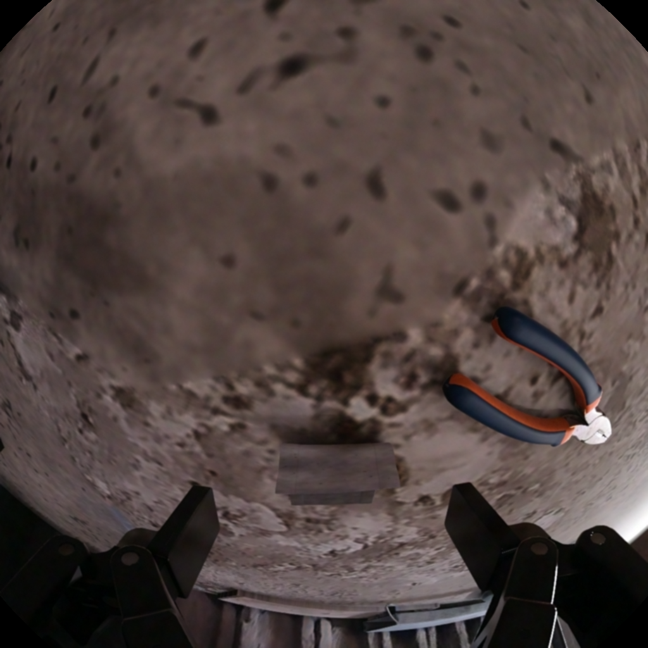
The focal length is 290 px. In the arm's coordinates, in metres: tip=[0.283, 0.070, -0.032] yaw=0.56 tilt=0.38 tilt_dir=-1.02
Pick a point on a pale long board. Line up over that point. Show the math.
Pale long board: pixel (290, 607)
Spot straight below the gripper: (331, 423)
Error right in the image ≈ -0.057 m
Error up in the image ≈ -0.439 m
Image right, in the arm's axes = (cos(yaw), sin(yaw)) = (cos(0.56), sin(0.56)) = (0.847, 0.531)
Image up, in the arm's axes = (-sin(yaw), cos(yaw)) = (-0.531, 0.847)
Move = error right × image right + error up × image up = -0.057 × (0.847, 0.531) + (-0.439) × (-0.531, 0.847) = (0.185, -0.402) m
New position = tip + move = (0.283, 0.070) + (0.185, -0.402) = (0.468, -0.332) m
Length of the move = √(0.185² + (-0.402)²) = 0.443 m
Lined up already (within 0.02 m)? 0.443 ≥ 0.02, so no
